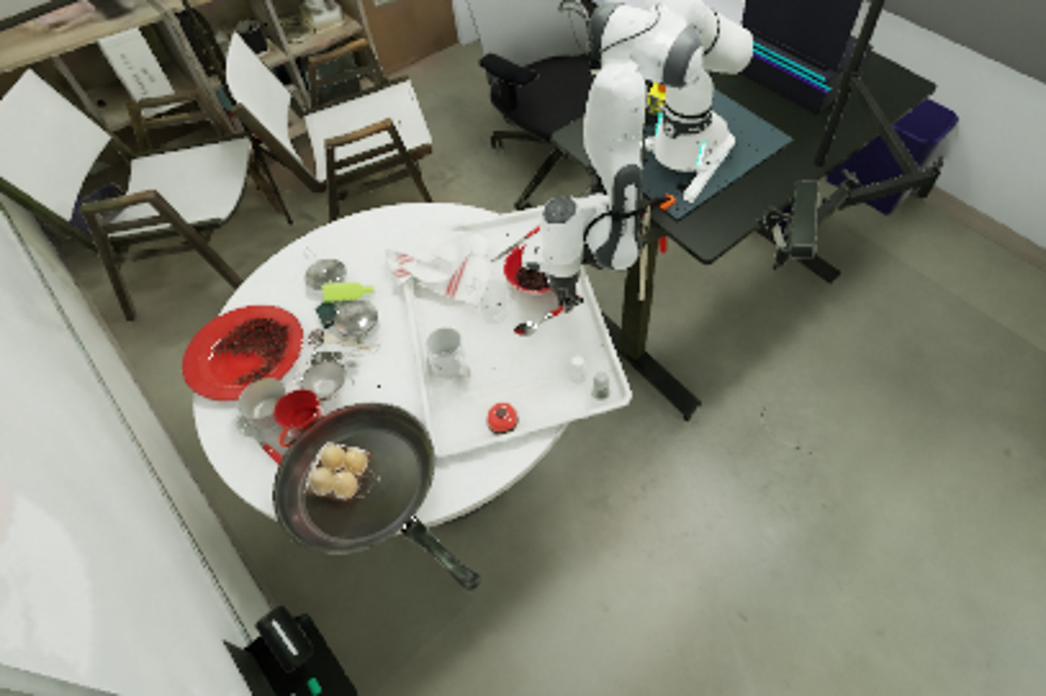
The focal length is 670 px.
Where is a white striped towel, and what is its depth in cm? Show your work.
Position in the image: (415, 250)
Edges: (393, 272), (462, 238)
Size in the image = √((462 - 393)² + (272 - 238)²) = 77 px
True size ≈ 19.7 cm
Distance = focal length · true size / size in the image = 670 · 19.7 / 77 = 171.4 cm
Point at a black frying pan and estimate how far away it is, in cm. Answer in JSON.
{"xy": [389, 440], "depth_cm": 144.5}
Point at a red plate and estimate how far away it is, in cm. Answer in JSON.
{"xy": [214, 378], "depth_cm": 152.3}
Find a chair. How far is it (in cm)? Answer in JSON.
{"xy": [371, 139], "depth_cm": 260.5}
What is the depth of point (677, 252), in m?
2.778
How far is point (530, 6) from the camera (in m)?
2.619
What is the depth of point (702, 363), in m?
2.444
